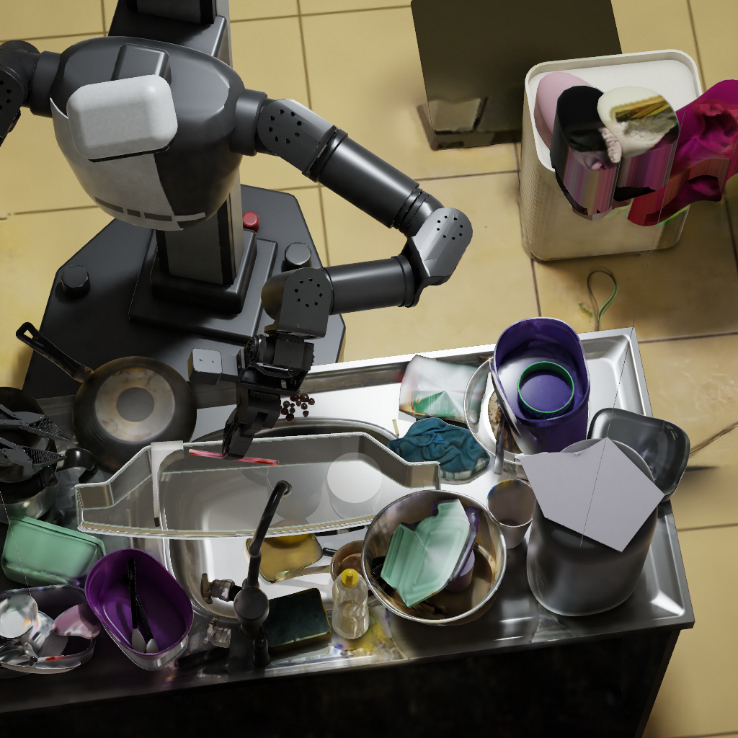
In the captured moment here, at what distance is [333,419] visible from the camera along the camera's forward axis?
4.505 m

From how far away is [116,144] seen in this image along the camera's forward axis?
157.34 inches

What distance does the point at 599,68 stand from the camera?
5.293 metres

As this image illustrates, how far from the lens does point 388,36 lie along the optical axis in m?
5.763

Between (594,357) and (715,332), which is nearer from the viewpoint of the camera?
(594,357)

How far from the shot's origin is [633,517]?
4.106 meters

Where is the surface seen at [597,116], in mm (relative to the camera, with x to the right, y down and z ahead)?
(430, -474, 4984)

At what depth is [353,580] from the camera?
13.613 ft

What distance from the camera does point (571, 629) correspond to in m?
4.342

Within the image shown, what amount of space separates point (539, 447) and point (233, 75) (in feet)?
2.626

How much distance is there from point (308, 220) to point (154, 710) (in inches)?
45.41

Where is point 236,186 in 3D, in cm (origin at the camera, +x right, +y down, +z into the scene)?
(-24.1, -33.1, 480.9)

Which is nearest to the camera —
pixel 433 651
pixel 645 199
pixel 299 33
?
pixel 433 651

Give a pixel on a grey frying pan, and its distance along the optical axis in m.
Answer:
(156, 398), 4.458 m

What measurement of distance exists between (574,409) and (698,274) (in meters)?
1.283

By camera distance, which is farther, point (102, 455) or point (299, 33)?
point (299, 33)

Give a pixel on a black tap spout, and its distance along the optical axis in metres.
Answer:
(255, 546), 4.136 metres

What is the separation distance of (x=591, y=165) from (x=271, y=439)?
88.5 cm

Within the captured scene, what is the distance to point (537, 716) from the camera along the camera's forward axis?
16.359 ft
